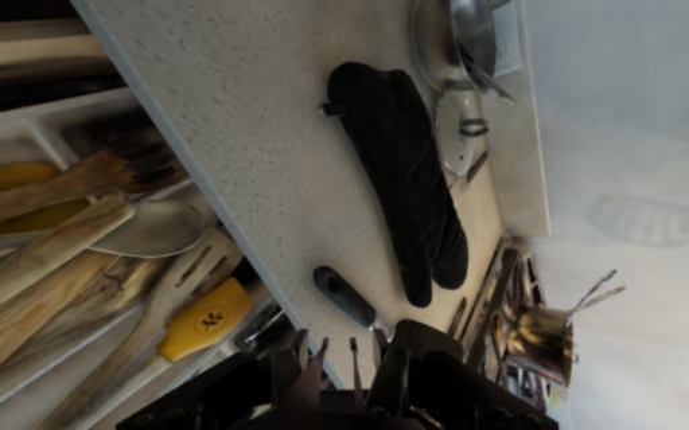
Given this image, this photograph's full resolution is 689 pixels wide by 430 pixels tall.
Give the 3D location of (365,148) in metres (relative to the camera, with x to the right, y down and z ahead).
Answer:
(0.023, -0.075, 0.273)

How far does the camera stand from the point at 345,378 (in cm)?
28.8

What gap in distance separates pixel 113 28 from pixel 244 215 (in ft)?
0.470

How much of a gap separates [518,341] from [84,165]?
789 millimetres

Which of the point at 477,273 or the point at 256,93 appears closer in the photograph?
the point at 256,93

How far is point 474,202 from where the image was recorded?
0.574 metres

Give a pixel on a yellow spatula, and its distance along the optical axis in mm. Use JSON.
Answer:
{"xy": [222, 308], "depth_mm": 285}

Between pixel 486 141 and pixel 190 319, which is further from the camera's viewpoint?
pixel 486 141

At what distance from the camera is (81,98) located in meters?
0.220

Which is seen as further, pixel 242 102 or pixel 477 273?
pixel 477 273

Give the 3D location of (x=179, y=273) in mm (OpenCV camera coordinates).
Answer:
(-174, 62, 257)

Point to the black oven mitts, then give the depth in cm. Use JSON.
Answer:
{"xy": [427, 231], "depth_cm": 33.6}

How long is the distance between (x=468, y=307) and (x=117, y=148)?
643mm

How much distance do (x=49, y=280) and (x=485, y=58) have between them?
657 mm

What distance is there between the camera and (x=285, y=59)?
0.237 metres

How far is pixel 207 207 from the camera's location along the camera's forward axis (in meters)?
0.328

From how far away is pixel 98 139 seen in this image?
248mm

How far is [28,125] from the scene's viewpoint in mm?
204

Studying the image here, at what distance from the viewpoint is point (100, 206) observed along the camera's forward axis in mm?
206

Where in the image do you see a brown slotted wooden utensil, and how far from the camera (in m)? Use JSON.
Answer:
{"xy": [93, 180], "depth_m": 0.219}
